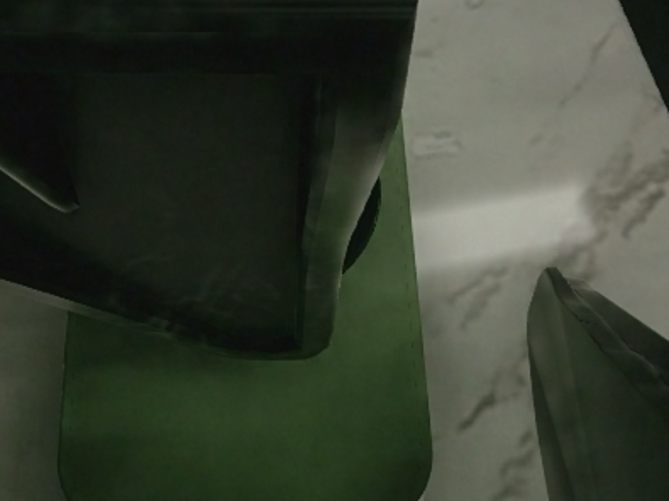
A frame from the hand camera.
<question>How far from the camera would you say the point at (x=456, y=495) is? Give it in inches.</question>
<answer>6.6 inches</answer>
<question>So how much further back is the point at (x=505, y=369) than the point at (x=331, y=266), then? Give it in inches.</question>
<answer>3.2 inches</answer>
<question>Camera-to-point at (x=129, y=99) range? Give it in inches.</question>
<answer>3.3 inches</answer>
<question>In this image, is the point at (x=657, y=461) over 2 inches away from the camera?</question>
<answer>Yes</answer>
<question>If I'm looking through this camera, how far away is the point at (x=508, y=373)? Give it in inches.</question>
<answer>7.0 inches</answer>
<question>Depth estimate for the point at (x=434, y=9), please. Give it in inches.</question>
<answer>8.4 inches</answer>
